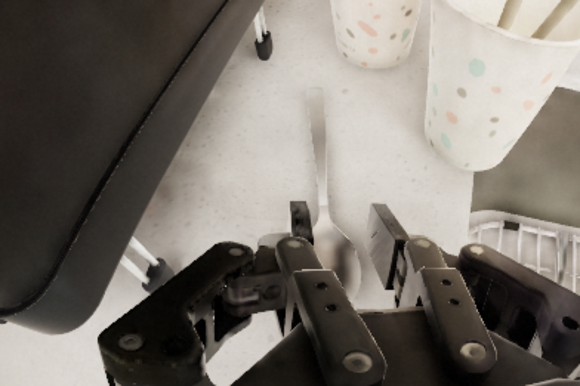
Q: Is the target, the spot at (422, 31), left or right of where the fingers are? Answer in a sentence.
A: Relative to the gripper, the spot at (422, 31) is on the right.
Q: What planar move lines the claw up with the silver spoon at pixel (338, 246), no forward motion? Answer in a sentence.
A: In the plane perpendicular to the gripper's axis, the tool must move to align with the silver spoon at pixel (338, 246) by 7 millimetres right and 27 millimetres down.
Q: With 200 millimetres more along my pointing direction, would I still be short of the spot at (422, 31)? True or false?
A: false
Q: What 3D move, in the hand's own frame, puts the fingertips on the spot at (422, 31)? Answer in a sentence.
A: The fingertips will meet the spot at (422, 31) after a gripper-frame move of 102 millimetres right, 92 millimetres up and 168 millimetres forward.
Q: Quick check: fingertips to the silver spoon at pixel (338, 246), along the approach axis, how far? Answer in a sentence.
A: Ignoring sideways offset, the silver spoon at pixel (338, 246) is ahead of the fingertips along the tool axis by 28 millimetres.
